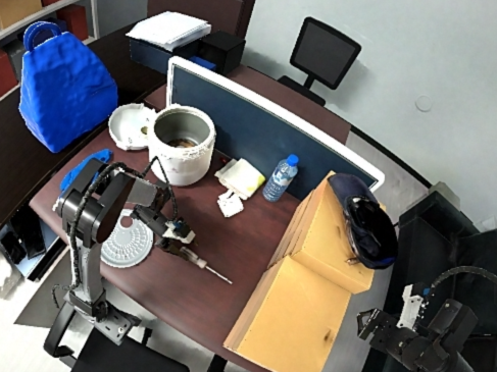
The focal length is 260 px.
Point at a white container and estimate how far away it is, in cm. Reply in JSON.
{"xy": [187, 134], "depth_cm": 88.4}
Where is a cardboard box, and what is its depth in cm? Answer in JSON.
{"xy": [282, 320], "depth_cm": 52.5}
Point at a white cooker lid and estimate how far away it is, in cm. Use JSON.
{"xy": [127, 118], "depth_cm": 93.0}
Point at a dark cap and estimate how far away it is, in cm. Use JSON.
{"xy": [360, 206], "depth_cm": 64.6}
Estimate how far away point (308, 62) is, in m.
1.785
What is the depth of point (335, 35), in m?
1.488
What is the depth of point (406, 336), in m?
0.310
